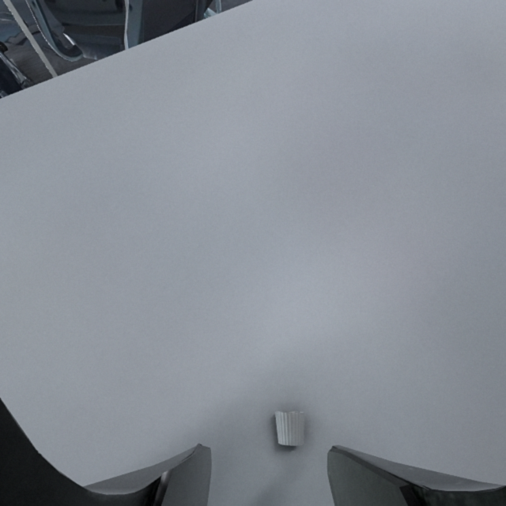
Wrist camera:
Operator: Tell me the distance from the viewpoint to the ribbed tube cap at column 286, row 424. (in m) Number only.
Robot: 0.150
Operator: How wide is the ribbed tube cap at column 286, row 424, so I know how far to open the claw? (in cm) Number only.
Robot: 1.5
